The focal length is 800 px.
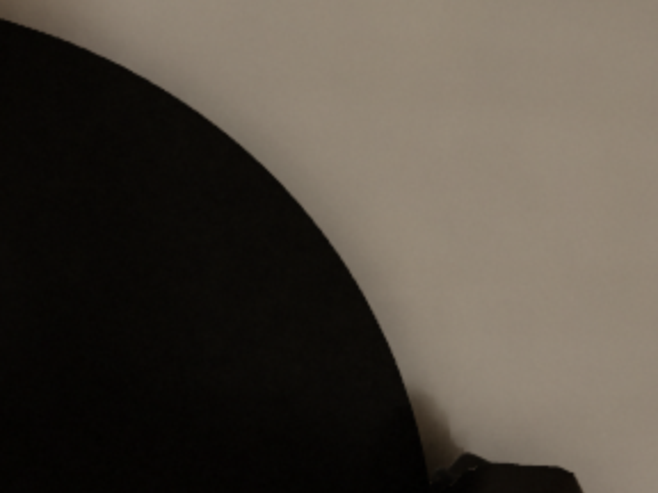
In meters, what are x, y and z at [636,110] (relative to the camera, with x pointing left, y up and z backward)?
(-0.047, 0.020, -0.132)

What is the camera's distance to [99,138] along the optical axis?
93 mm

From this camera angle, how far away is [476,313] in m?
0.108

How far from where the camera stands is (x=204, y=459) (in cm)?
8.4

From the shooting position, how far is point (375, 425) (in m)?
0.093

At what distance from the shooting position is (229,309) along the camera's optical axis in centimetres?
9.1

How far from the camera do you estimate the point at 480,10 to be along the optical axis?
0.128m

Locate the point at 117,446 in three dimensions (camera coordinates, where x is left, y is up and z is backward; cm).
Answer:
(2.2, -2.1, -8.1)

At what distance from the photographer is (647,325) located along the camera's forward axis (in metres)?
0.118

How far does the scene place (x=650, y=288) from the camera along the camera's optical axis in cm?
12.0

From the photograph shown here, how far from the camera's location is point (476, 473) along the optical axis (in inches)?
3.21

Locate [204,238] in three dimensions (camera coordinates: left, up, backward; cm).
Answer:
(1.5, 0.1, -9.3)
